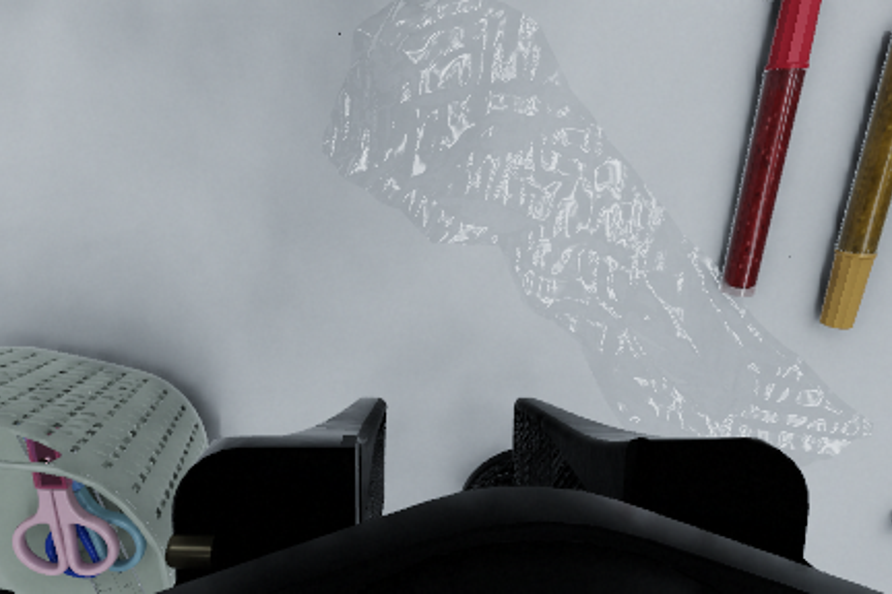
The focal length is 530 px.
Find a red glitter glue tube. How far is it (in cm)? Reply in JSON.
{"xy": [748, 256], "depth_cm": 23.6}
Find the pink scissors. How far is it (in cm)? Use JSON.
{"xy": [60, 504], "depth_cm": 28.2}
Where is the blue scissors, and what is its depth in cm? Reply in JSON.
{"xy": [131, 526], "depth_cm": 29.5}
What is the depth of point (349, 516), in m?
0.07
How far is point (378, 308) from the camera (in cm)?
26.4
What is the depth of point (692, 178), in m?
0.24
